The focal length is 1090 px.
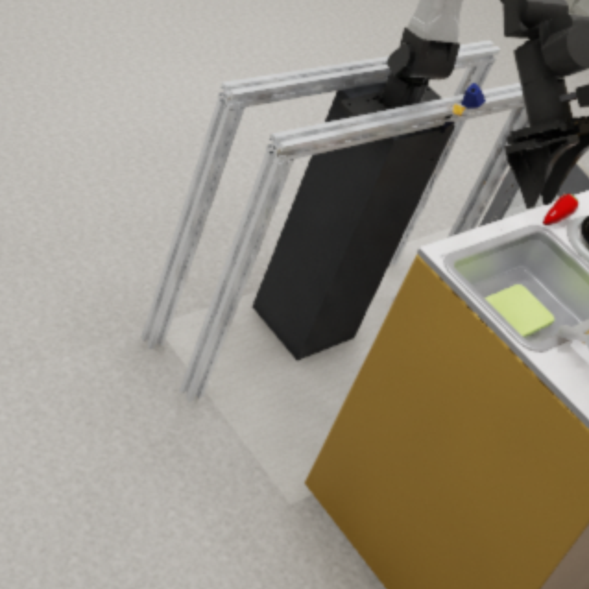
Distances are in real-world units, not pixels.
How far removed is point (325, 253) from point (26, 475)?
57.1cm

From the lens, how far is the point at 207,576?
5.259ft

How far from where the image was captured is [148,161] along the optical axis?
2.228 metres

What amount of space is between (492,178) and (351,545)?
2.234 feet

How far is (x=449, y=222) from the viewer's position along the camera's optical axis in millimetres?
2393

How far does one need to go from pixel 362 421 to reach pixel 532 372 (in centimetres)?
34.3

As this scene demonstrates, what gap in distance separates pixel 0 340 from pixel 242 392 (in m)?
0.399

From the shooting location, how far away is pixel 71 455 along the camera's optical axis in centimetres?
167.7

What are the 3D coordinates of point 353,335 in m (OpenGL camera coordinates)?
(0.110, -0.071, -2.022)

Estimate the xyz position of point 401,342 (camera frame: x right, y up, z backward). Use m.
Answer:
(0.148, -0.064, -1.510)

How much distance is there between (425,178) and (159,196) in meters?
0.619

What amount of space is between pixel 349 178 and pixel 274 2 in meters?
1.317

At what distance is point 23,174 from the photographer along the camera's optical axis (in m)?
2.085

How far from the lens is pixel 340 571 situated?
1674 millimetres

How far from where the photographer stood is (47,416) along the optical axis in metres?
1.713

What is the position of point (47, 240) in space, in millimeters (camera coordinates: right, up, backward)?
(-441, 99, -1979)

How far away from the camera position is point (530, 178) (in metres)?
1.381

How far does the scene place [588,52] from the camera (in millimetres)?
1287
